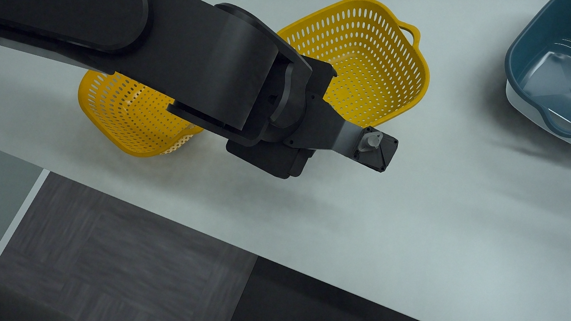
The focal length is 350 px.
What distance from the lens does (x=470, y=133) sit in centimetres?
51.3

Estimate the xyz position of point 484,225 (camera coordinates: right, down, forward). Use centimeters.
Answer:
(26.9, 8.8, 47.2)

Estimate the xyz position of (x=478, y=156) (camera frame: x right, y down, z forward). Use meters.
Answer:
(0.277, -0.005, 0.501)

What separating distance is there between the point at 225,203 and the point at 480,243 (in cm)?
35.8

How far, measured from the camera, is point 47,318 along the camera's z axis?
0.12 metres

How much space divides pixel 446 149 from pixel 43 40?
0.49 meters

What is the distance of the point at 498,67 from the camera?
540 millimetres

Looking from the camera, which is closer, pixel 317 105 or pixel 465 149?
pixel 317 105

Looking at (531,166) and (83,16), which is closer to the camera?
(83,16)

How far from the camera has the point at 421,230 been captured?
479 millimetres

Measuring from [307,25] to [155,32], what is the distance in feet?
0.86

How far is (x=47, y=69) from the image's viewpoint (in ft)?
2.10

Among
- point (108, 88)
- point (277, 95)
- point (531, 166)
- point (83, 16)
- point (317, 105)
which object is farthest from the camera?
point (108, 88)

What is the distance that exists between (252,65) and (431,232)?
381 mm

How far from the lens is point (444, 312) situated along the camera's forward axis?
44.5 cm

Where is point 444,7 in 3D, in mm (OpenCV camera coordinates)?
(266, -256, 584)

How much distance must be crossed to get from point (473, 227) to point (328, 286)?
1.842 feet

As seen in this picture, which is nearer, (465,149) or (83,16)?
(83,16)

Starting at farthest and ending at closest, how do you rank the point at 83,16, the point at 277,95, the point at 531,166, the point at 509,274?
1. the point at 531,166
2. the point at 509,274
3. the point at 277,95
4. the point at 83,16

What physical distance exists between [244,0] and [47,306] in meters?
0.61

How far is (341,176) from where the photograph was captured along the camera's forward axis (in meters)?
0.52

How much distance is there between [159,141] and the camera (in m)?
0.56

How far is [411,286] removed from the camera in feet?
1.51
